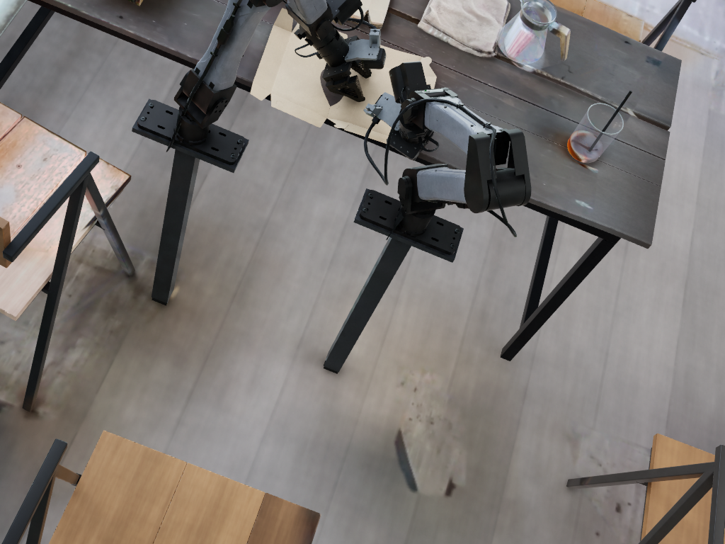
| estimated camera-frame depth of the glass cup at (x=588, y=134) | 2.1m |
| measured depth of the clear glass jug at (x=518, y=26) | 2.2m |
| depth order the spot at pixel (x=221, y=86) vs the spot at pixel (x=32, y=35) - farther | the spot at pixel (x=32, y=35) |
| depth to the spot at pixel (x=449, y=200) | 1.8m |
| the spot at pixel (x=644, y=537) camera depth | 2.0m |
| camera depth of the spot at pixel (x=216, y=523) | 1.8m |
